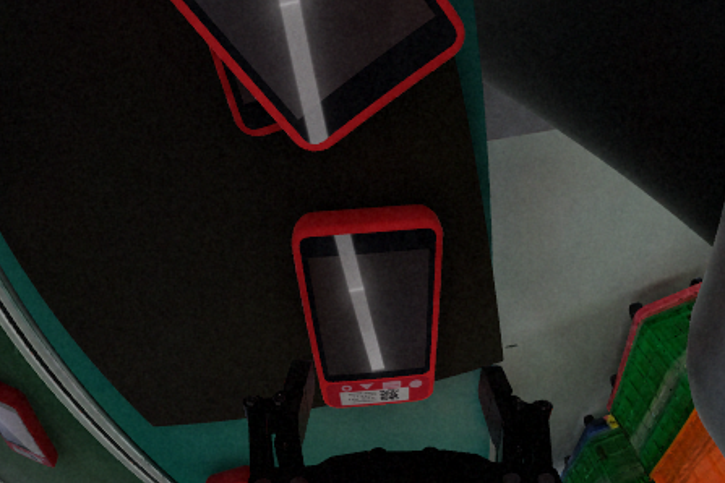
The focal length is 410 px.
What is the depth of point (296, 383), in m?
0.14
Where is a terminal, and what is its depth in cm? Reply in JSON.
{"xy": [390, 250], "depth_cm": 16.8}
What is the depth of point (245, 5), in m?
0.10
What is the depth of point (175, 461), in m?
0.29
